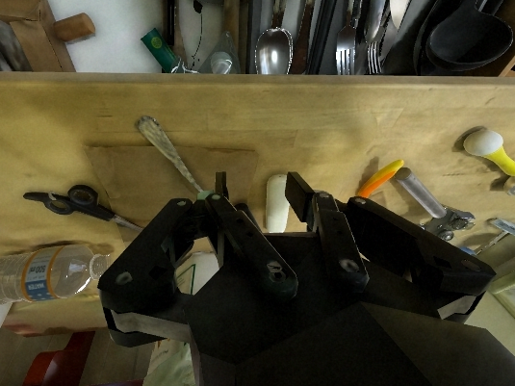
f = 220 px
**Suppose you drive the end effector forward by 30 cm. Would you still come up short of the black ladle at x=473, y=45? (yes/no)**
no

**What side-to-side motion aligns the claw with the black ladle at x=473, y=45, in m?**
0.334 m to the right

